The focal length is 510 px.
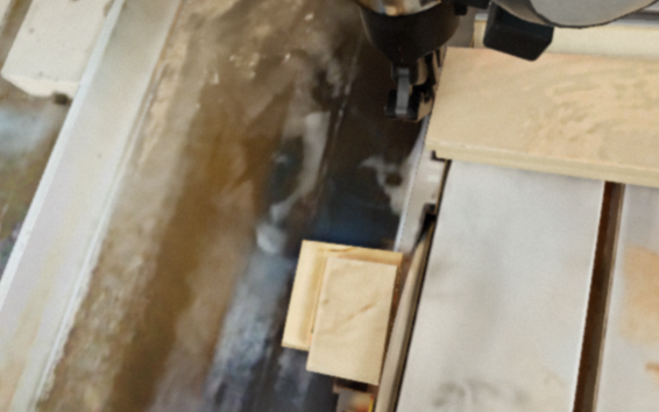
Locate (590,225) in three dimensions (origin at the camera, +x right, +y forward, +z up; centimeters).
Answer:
(22.2, 43.7, -1.6)

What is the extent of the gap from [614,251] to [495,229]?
96 millimetres

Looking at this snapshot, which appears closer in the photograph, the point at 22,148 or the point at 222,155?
the point at 222,155

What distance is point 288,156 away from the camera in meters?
0.537

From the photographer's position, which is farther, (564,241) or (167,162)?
(167,162)

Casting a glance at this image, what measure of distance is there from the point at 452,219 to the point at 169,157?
320mm

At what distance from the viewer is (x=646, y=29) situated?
40.2 cm

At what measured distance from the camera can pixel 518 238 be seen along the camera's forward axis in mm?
450

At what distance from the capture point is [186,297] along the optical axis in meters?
0.518

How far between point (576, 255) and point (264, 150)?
1.040 ft

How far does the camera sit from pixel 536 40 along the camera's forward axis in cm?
30.5

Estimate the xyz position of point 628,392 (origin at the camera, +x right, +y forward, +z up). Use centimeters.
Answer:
(23.0, 39.3, -14.4)

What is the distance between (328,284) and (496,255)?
150 millimetres

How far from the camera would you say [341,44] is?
56.2 centimetres

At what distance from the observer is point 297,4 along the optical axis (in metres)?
0.596

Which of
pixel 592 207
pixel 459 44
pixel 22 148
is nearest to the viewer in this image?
pixel 592 207

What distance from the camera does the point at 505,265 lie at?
0.445 m
